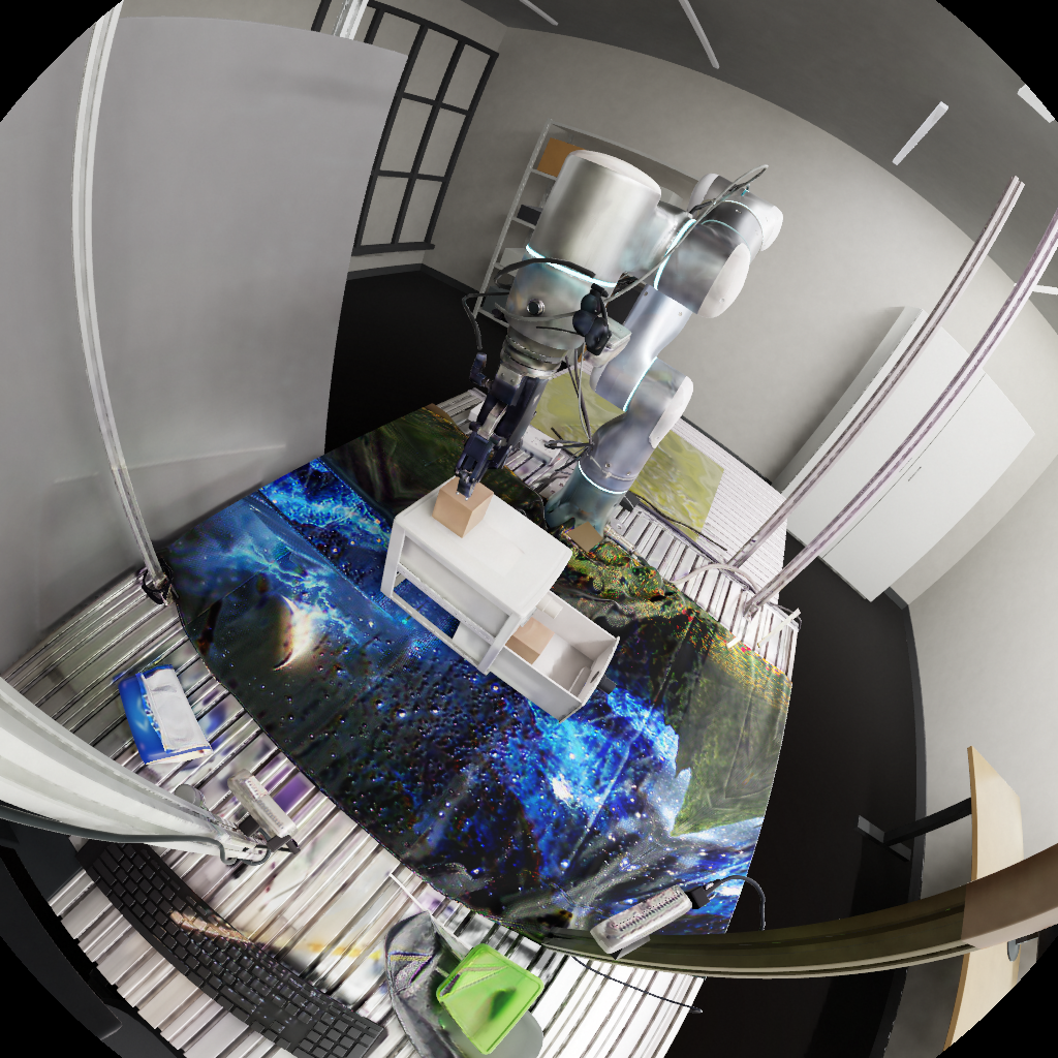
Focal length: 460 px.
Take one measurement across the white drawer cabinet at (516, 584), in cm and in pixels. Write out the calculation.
Actual span ≈ 25.7 cm
Edge pixels: (464, 657), (552, 536)
Span in the image = √((552 - 464)² + (657 - 536)²) = 150 px
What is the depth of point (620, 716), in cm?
78.5
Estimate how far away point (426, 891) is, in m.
0.483
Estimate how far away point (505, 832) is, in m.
0.580
